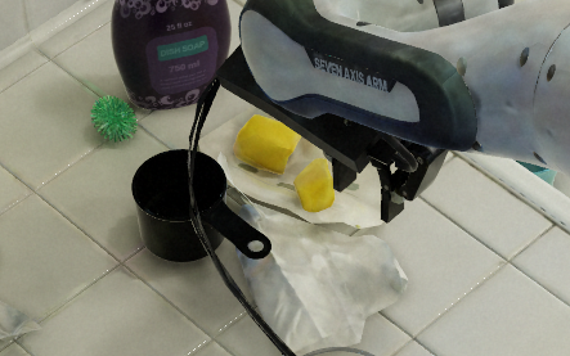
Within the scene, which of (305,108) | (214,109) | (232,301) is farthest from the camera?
(214,109)

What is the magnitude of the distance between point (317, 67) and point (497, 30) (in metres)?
0.15

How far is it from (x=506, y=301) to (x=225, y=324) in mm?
225

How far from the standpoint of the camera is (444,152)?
164.0cm

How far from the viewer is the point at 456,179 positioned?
1.86 metres

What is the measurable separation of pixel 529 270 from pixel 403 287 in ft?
0.35

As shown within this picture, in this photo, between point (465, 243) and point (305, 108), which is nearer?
point (305, 108)

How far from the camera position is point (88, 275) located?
1804 millimetres

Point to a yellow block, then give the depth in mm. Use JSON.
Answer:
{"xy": [317, 192], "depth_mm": 1818}

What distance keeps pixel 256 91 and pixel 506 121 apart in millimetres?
346

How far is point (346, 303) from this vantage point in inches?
69.76

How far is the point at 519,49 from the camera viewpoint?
1245 millimetres

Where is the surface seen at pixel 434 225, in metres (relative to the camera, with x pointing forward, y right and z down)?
(1.829, 0.123, 0.039)

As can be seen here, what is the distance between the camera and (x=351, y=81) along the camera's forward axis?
4.432ft

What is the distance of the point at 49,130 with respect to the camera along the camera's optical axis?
1.92 meters

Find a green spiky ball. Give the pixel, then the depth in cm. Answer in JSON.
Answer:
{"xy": [108, 112], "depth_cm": 188.0}

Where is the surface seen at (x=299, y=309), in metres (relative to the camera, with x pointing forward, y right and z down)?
(1.758, 0.011, 0.104)

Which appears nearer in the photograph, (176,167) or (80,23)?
(176,167)

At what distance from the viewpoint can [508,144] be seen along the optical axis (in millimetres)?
1270
